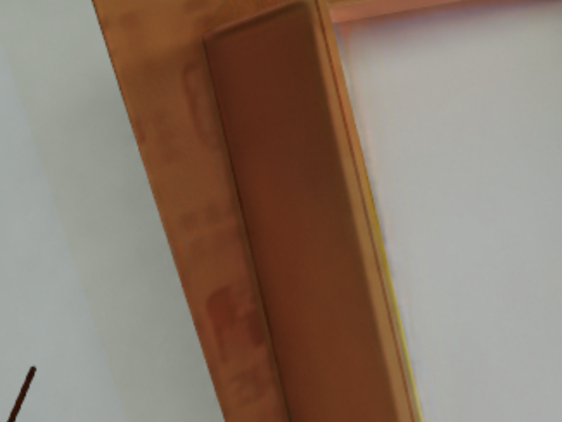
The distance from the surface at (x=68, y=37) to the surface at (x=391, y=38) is 14.9 cm.
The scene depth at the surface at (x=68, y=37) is 39.6 cm.
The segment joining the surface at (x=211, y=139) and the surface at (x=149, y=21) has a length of 4.9 cm.
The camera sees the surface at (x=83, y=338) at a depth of 40.0 cm.
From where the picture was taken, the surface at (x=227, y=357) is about 43.1 cm away.
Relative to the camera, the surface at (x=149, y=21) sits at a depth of 41.4 cm.
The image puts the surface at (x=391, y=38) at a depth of 48.4 cm.
